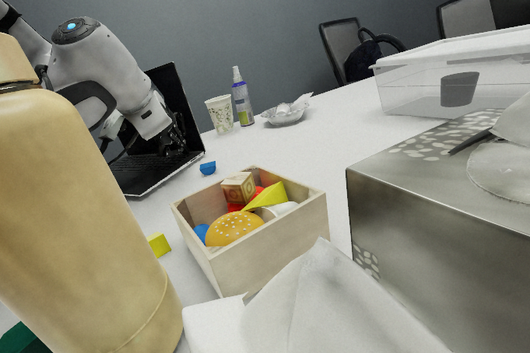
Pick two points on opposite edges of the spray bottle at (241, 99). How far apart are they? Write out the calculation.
Real size: about 14.0 cm
Edge pixels: (238, 82), (247, 125)
Size in pixels = sqrt((247 - 238)^2 + (125 - 82)^2) = 44 px
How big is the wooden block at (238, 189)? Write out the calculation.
Real size: about 4.3 cm
Edge pixels: (234, 171), (243, 204)
Size in pixels = sqrt((243 - 234)^2 + (204 - 171)^2) = 34 px
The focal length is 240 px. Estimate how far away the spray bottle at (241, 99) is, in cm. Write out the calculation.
Distance from the camera = focal length * real size / size in pixels = 240 * 14.0 / 44 = 76.4 cm
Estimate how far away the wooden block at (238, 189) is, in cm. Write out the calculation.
Distance from the camera = focal length * real size / size in pixels = 240 * 4.3 / 34 = 30.4 cm
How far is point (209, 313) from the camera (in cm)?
15.7
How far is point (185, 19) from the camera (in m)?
1.60
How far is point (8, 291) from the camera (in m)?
0.13
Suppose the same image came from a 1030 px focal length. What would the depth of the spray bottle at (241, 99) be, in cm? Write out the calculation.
Distance from the camera = focal length * real size / size in pixels = 1030 * 14.0 / 44 = 327.7 cm
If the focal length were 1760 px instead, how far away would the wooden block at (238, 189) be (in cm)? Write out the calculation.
Distance from the camera = focal length * real size / size in pixels = 1760 * 4.3 / 34 = 222.6 cm
